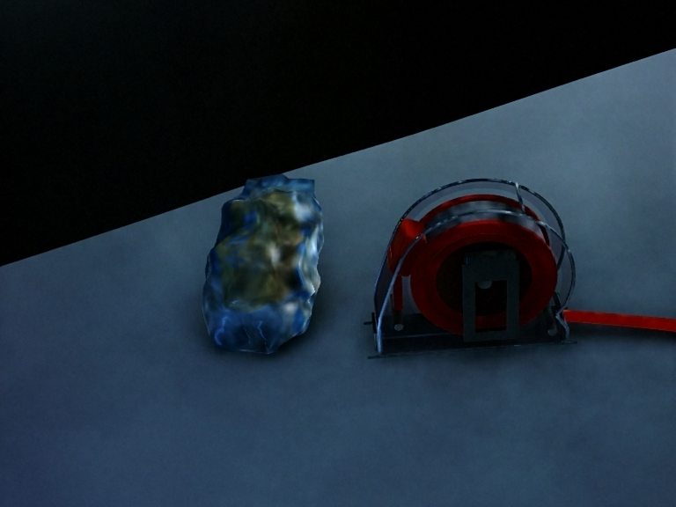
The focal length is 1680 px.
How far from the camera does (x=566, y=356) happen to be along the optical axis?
2.031 feet

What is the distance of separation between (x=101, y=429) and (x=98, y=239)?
13.3 centimetres

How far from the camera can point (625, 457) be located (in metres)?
0.567

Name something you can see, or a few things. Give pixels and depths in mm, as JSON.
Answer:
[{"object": "crumpled bag", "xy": [257, 305], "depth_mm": 623}, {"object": "tape measure", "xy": [475, 243], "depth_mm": 602}]

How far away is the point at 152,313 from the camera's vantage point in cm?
65.8

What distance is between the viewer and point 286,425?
59.2 cm

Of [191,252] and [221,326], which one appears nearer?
[221,326]

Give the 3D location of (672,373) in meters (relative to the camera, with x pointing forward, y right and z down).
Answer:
(0.606, 0.120, 0.043)

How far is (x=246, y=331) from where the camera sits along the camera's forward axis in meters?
0.633

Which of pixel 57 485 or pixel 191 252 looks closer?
pixel 57 485

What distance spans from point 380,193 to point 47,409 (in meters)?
0.192

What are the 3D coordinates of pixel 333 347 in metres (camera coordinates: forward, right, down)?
(0.632, -0.002, 0.035)

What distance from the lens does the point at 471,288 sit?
1.981ft

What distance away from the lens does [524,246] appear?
60.4 cm

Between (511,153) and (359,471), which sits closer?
(359,471)

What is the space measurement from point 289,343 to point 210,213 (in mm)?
107

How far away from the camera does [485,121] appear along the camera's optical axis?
0.784 m

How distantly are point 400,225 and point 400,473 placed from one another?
3.83 inches
